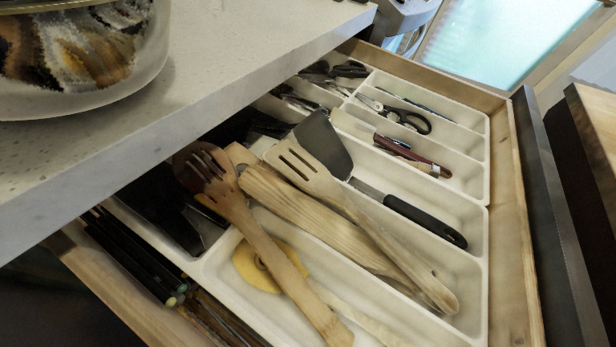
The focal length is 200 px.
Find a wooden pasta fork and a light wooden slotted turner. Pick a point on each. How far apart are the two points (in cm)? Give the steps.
Wooden pasta fork: pixel (279, 267), depth ≈ 22.0 cm
Light wooden slotted turner: pixel (427, 282), depth ≈ 23.5 cm
Difference in the image plane ≈ 16.9 cm
Depth difference = 23.5 − 22.0 = 1.5 cm
Distance = √(difference in the image plane² + depth difference²) = √(16.9² + 1.5²) = 17.0 cm
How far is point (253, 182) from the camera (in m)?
0.24
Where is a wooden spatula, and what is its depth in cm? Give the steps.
Location: (334, 227)
Opposite edges: (242, 172), (412, 280)
Apparent span = √((412 − 242)² + (280 − 172)²) = 201 px
True span ≈ 24.1 cm
Depth = focal length × true span / apparent span = 200 × 24.1 / 201 = 24.0 cm
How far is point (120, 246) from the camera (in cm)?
21.3
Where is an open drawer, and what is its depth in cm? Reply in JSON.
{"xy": [538, 279], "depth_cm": 20.1}
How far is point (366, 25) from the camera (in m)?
0.47
